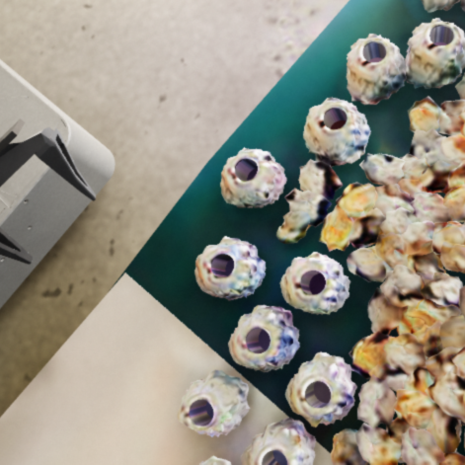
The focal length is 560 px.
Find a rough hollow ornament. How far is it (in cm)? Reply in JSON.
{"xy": [204, 414], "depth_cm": 34.3}
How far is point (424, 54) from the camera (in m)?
0.349
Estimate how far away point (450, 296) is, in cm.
31.1
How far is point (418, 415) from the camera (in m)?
0.301
